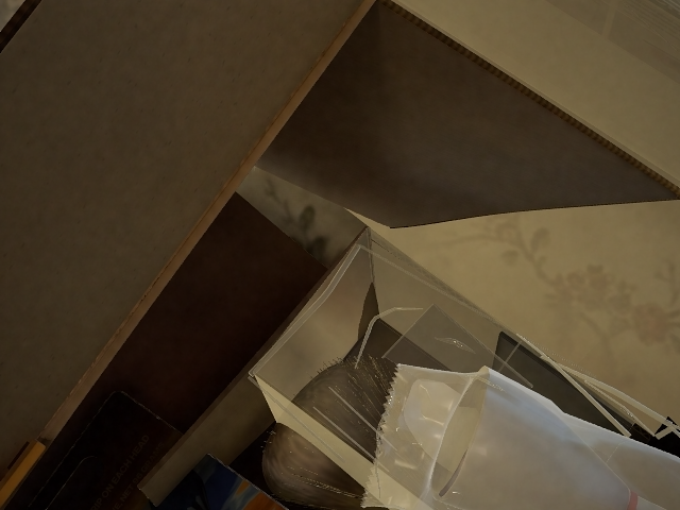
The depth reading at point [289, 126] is 45.1 centimeters.
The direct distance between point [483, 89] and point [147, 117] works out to 10.9 centimeters.
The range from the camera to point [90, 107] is 23.3 centimeters.
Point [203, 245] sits 54.0 centimeters from the camera.
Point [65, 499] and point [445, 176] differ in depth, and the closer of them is point [445, 176].
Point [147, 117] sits 25.3 centimeters from the camera.
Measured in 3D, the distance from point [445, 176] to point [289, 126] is 5.0 centimeters.
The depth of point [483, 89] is 34.0 centimeters.
